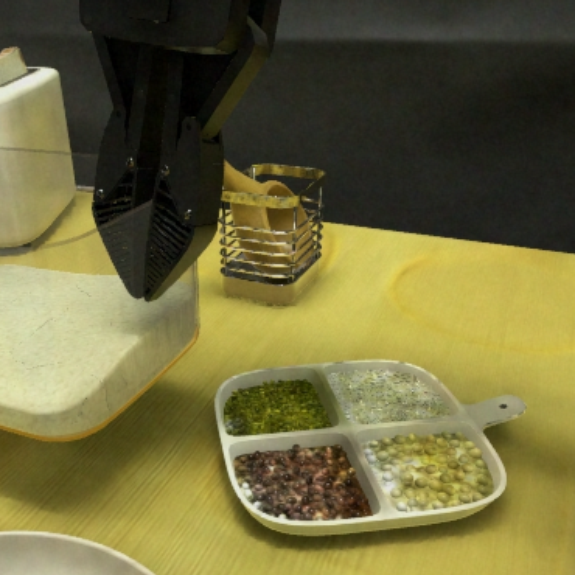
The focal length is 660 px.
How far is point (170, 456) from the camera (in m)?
0.433
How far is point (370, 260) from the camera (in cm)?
70.6
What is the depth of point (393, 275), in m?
0.670
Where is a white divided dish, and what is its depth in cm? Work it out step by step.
Position in the image: (466, 425)
Opposite edges: (223, 457), (484, 435)
Size in the image = sqrt((484 - 223)^2 + (457 - 435)^2) = 262 px
Real size ≈ 16.4 cm
Distance from the camera = focal length * real size / size in the image = 660 * 16.4 / 262 = 41.3 cm
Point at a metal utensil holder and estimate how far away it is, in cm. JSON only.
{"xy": [263, 286], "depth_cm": 60.8}
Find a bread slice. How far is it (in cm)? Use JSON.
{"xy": [6, 67], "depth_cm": 75.7}
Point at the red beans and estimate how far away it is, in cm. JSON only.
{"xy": [280, 463], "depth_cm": 40.7}
